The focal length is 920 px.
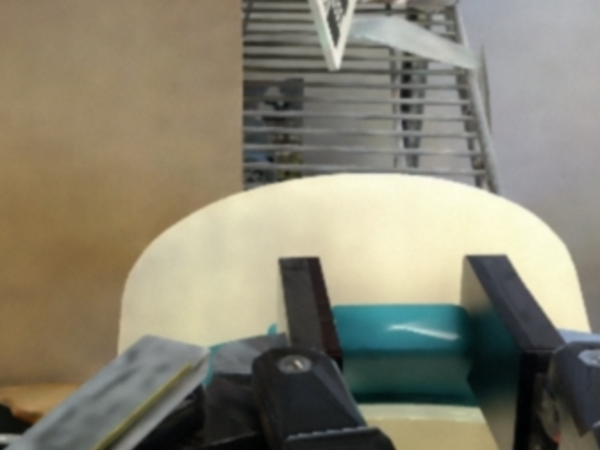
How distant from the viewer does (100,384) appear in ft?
0.365

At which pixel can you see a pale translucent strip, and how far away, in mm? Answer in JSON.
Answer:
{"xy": [399, 36], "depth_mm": 607}

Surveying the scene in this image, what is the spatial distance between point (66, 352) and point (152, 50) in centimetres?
11.7

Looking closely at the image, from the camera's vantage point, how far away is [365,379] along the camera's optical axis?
168 mm

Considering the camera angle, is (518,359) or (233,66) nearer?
(518,359)

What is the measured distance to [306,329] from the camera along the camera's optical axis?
140mm

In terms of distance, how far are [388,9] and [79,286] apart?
0.404 metres

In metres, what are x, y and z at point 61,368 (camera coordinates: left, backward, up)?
(0.091, -0.341, -0.055)

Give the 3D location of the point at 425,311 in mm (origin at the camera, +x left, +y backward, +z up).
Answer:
(-22, -162, -15)

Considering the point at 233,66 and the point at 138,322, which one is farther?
the point at 233,66

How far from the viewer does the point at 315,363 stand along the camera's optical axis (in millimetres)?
124

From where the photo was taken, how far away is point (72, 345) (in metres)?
0.339

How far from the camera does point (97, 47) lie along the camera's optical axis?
0.313 meters

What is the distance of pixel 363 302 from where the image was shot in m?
0.185

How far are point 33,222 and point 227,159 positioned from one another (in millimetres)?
74

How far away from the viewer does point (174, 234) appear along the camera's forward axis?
0.699ft

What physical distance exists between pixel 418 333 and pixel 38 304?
0.210m
